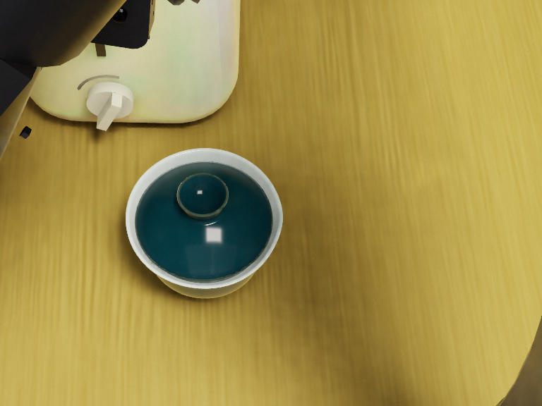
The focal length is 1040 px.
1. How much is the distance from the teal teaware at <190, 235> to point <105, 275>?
7.8 centimeters
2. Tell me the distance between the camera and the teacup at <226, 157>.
57.9 centimeters
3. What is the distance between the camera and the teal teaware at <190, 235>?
53.9 centimeters
